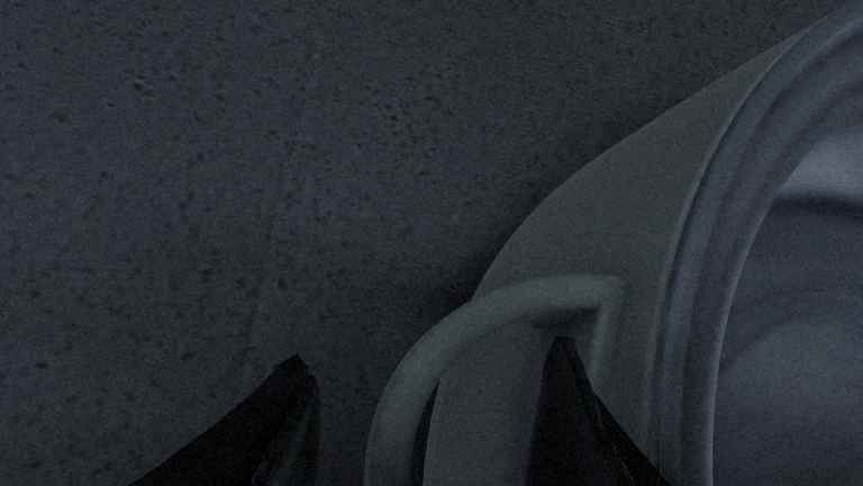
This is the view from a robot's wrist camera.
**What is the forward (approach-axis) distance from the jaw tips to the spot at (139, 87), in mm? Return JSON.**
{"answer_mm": 150}

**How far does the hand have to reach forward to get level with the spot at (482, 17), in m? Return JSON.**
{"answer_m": 0.208}

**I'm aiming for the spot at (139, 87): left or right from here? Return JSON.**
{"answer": "left"}

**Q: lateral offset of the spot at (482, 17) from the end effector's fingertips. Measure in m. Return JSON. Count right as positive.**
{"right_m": 0.012}

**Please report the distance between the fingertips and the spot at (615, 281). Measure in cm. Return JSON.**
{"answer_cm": 4.5}

